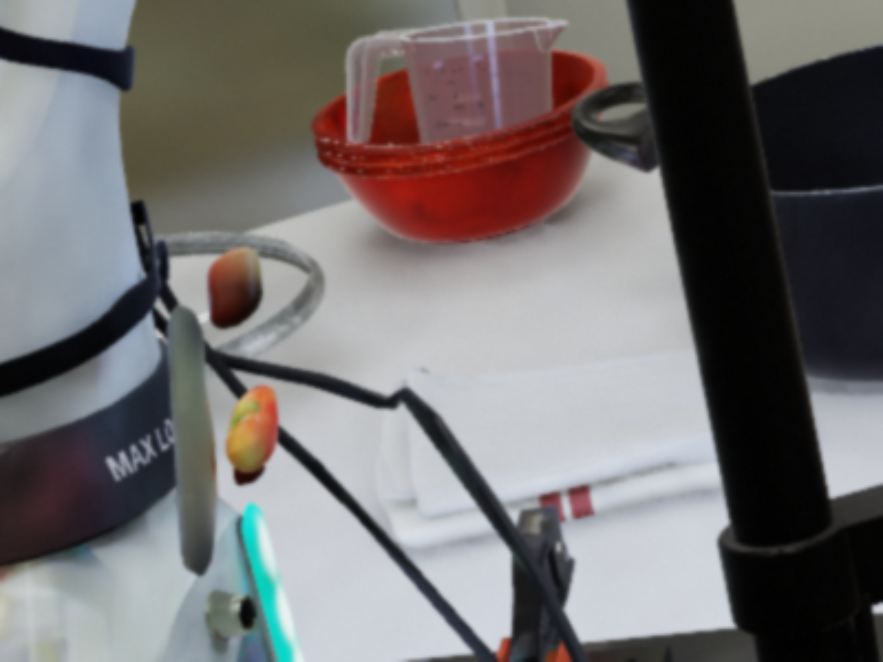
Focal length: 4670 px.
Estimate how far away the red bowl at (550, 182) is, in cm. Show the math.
Physical size ≈ 12.3 cm
Opposite edges: (357, 201), (584, 177)
Size in the image = √((584 - 357)² + (201 - 177)²) = 228 px
Depth = focal length · physical size / size in the image = 4670 · 12.3 / 228 = 251.9 cm
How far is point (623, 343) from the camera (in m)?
2.318
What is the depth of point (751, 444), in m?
1.254
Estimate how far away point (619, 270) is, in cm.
242.9
